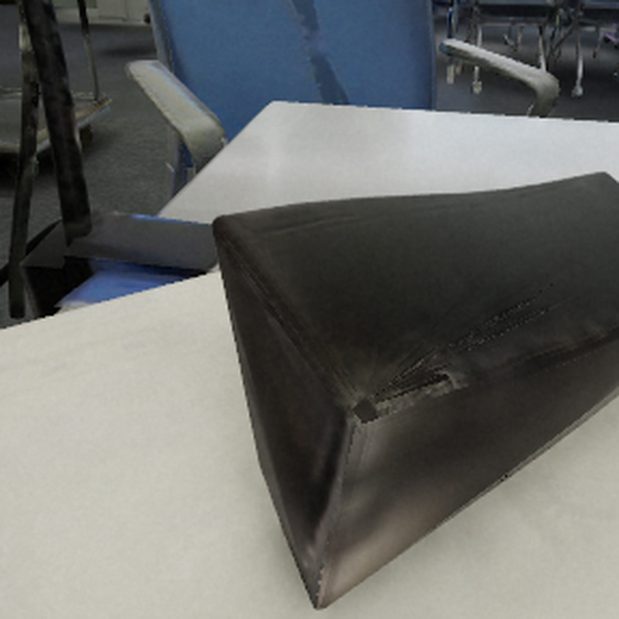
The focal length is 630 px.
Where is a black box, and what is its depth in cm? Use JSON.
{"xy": [381, 332], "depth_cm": 10.4}
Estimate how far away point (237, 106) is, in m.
0.921
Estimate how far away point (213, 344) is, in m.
0.181
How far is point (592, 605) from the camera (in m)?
0.118
